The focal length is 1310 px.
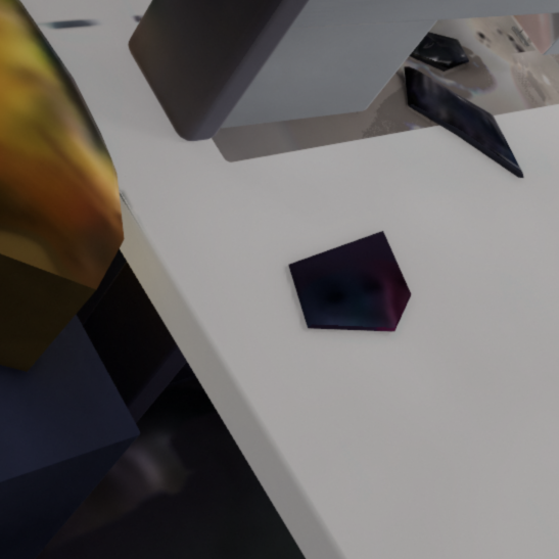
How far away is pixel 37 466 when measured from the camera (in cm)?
106.4

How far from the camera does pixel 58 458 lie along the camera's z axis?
42.46 inches

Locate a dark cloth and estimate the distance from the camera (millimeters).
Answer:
[339,300], 1152 millimeters

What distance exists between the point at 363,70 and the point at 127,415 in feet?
1.326

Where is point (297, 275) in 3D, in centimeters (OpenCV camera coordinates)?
(1.6, -0.4, 115.0)

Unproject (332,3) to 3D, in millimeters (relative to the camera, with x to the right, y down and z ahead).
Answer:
(46, -237, 1128)

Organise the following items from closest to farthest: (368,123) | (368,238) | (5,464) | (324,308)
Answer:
1. (5,464)
2. (324,308)
3. (368,238)
4. (368,123)

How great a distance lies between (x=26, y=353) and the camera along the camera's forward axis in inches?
42.81

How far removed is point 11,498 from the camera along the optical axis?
109.3 centimetres

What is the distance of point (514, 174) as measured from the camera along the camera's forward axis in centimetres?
140.9

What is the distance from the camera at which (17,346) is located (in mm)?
1080

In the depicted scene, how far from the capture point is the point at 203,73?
1140 mm

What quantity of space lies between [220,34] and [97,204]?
7.16 inches

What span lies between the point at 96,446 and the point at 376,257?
309mm

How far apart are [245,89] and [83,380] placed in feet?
0.956

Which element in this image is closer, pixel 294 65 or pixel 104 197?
pixel 104 197

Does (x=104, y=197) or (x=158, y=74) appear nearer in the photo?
(x=104, y=197)

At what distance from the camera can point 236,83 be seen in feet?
3.725
